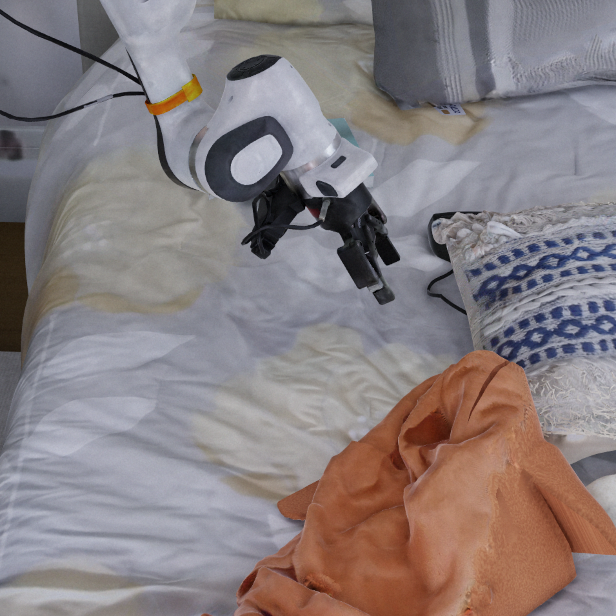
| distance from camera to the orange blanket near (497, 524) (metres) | 2.2 |
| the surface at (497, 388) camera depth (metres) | 2.3 |
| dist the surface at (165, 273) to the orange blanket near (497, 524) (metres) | 0.7 |
